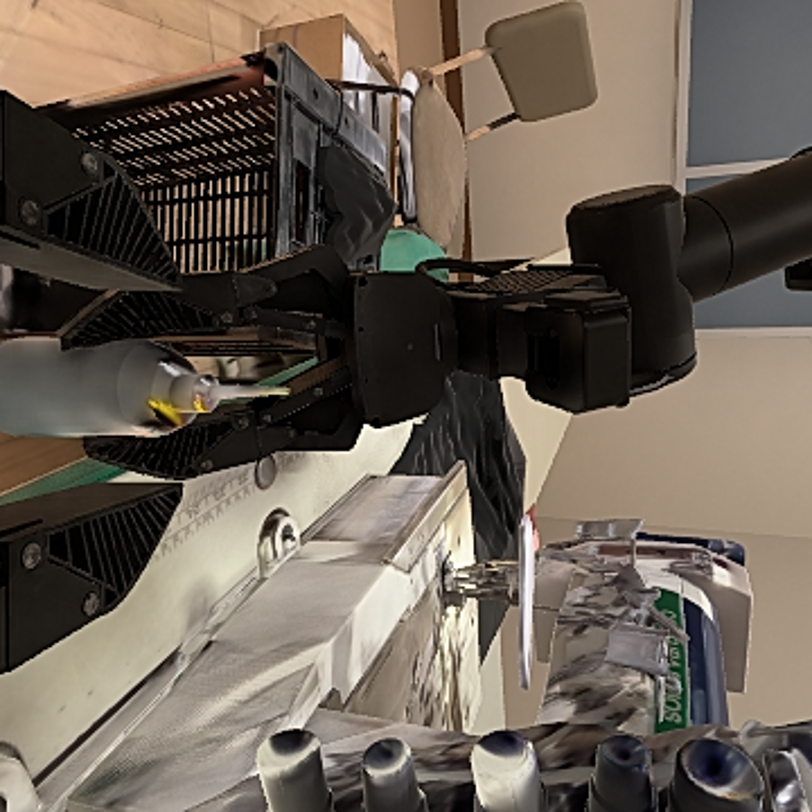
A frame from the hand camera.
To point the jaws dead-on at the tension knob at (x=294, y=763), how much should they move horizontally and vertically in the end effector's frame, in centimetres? 3 centimetres right; 12 centimetres down
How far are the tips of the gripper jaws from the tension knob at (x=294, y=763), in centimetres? 13 centimetres
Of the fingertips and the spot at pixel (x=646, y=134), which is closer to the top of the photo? the spot at pixel (x=646, y=134)
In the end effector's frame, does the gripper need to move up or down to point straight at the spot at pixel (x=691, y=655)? down
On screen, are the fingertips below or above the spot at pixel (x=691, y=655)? above
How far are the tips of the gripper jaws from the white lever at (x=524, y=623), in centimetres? 23 centimetres
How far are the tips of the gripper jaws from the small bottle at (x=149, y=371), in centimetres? 6 centimetres
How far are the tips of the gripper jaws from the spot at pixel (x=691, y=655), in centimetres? 33 centimetres
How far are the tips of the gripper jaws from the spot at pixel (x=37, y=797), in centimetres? 22 centimetres
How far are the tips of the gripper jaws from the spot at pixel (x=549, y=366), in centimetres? 17 centimetres
